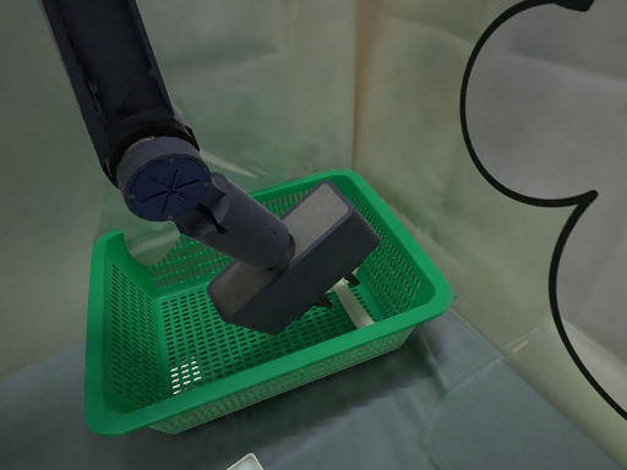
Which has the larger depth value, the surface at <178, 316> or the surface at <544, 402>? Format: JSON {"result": "surface at <178, 316>"}
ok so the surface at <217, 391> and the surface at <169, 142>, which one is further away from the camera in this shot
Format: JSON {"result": "surface at <217, 391>"}
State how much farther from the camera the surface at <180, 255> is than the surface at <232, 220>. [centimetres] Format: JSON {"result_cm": 27.3}
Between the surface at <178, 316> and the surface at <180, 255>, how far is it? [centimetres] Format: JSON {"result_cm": 7.8}
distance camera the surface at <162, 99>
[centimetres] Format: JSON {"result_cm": 24.1}
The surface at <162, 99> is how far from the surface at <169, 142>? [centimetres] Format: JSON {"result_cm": 2.7}
